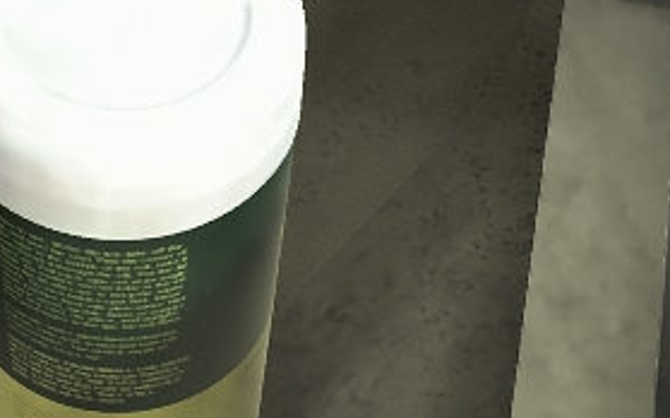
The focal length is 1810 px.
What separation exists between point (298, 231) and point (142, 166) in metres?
0.251

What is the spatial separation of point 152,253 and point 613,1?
156 mm

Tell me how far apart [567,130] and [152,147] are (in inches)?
7.50

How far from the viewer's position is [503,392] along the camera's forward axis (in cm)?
60.9

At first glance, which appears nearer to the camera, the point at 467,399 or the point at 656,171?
the point at 656,171

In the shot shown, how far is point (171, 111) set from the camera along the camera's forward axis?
394 mm

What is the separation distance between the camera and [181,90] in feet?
1.309

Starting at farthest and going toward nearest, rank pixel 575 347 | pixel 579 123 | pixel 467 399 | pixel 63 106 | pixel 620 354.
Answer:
1. pixel 467 399
2. pixel 579 123
3. pixel 575 347
4. pixel 63 106
5. pixel 620 354

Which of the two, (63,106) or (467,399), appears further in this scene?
(467,399)

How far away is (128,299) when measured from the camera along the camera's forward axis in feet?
1.412

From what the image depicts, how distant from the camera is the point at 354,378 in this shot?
1.992 ft

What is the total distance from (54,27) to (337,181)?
25.7 centimetres

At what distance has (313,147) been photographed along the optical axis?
2.165 ft

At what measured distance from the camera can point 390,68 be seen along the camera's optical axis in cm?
68.5

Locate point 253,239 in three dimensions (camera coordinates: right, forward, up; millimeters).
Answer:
(-20, 438, -7)

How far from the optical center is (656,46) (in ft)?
1.294

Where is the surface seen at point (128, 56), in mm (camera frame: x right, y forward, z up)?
(-46, 403, 34)
